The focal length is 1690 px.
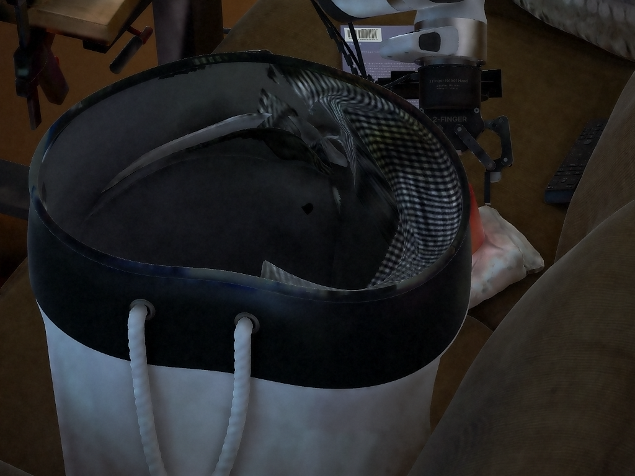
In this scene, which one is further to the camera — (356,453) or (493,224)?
(493,224)

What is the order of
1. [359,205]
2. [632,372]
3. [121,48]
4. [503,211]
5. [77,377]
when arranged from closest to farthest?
[632,372], [77,377], [359,205], [503,211], [121,48]

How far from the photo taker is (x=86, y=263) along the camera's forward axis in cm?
145.5

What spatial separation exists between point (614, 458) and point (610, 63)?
1.102 metres

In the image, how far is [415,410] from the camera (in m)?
1.619

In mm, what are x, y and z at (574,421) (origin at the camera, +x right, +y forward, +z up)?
(211, 1384, -151)

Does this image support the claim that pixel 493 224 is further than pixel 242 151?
Yes

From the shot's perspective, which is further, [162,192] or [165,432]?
[162,192]

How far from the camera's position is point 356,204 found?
5.512ft

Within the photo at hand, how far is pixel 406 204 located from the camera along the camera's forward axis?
155.7cm

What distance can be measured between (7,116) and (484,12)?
120.0cm

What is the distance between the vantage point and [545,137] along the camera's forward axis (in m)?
2.235

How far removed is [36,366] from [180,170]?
37.1cm

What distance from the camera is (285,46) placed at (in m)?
2.317

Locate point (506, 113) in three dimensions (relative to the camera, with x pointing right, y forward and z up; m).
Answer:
(0.252, 2.255, 0.167)

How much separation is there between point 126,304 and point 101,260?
0.048 meters

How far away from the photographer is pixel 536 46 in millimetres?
2362

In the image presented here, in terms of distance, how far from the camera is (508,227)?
6.805 feet

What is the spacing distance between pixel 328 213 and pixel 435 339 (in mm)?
244

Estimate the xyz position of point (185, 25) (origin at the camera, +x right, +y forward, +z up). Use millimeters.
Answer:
(-179, 2296, 290)

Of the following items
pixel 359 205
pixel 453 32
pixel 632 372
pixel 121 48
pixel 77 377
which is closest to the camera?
pixel 632 372

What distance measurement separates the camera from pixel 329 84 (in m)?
1.625
